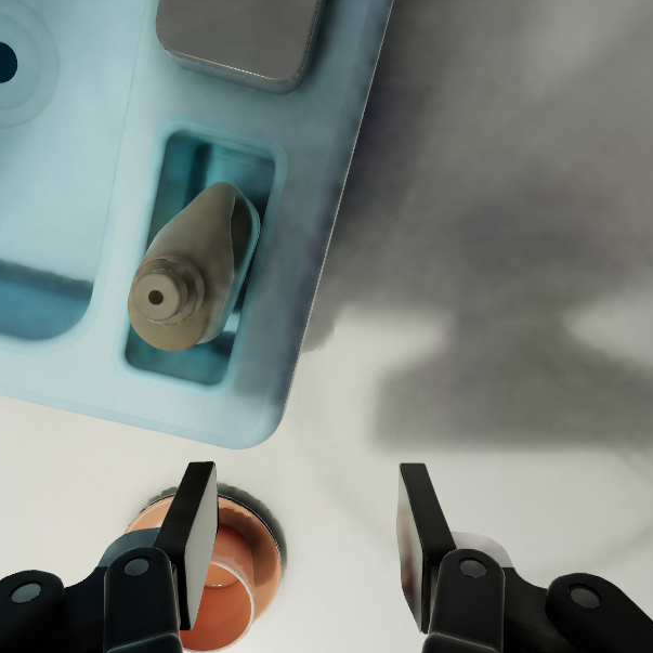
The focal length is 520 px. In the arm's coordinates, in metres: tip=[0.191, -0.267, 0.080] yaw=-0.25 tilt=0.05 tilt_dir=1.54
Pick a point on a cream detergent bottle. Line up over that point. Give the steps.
Cream detergent bottle: at (185, 253)
Going straight down, the gripper lands at: (312, 343)
Gap right in the image ≈ -0.035 m
Gap up in the image ≈ 0.065 m
Image right, in the arm's axes = (cos(yaw), sin(yaw)) = (cos(-0.25), sin(-0.25)) = (0.969, -0.247)
Image up, in the arm's axes = (-sin(yaw), cos(yaw)) = (0.247, 0.969)
Move = gap right * image right + gap up * image up = -0.035 * (0.969, -0.247) + 0.065 * (0.247, 0.969) = (-0.018, 0.072) m
Goal = tip + move = (0.191, -0.267) + (-0.018, 0.072) = (0.173, -0.195) m
Length of the move = sqrt((-0.018)^2 + 0.072^2) = 0.074 m
Lined up to begin with (within 0.02 m)? 0.074 >= 0.02, so no
